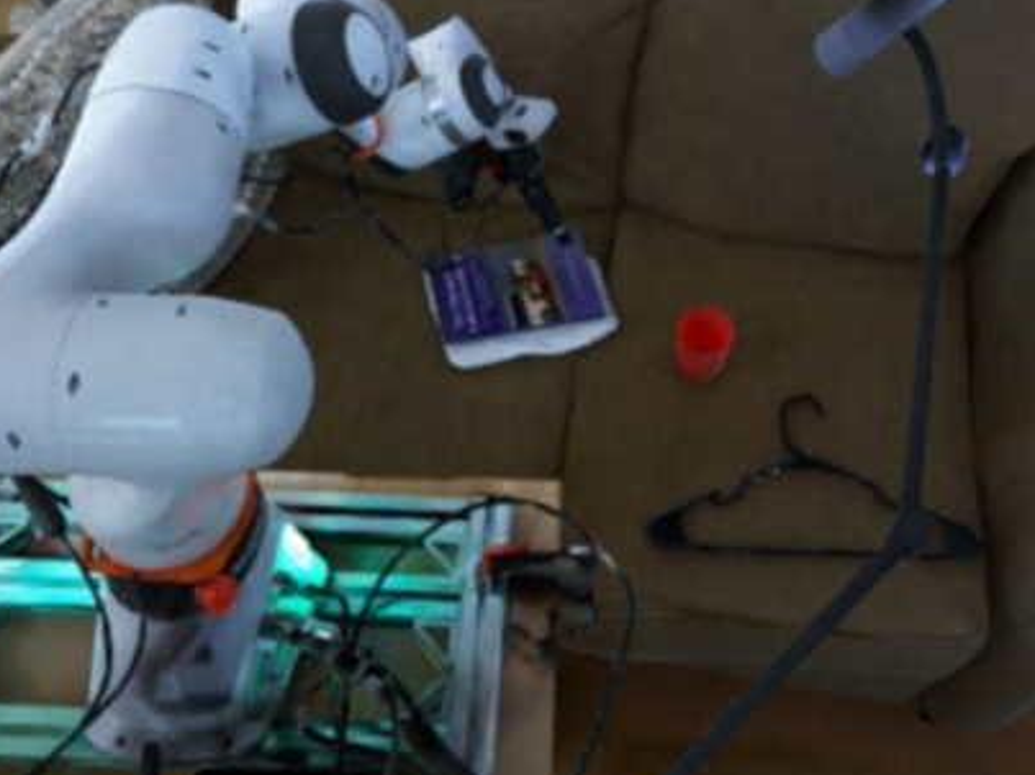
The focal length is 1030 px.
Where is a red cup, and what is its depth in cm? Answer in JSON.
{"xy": [702, 345], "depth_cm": 142.6}
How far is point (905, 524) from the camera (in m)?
0.64
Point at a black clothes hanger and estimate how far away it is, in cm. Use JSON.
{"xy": [658, 529], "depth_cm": 125.2}
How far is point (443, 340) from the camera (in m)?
1.38
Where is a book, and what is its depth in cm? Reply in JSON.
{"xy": [507, 286], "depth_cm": 145.6}
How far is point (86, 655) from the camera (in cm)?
89.3
